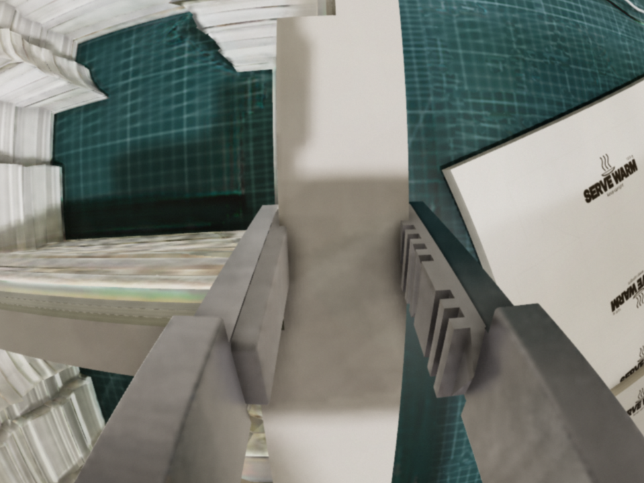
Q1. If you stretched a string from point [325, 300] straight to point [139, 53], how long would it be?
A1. 27.2 centimeters

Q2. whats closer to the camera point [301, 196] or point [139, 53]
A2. Point [301, 196]

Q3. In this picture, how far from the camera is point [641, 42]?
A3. 21.2 centimeters

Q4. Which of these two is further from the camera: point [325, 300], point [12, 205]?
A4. Point [12, 205]

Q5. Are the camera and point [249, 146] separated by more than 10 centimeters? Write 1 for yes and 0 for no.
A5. 1

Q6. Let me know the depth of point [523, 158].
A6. 21.6 centimeters

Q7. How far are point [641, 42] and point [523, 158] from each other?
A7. 23.8 centimeters

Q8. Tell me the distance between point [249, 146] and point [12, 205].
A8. 18.3 centimeters

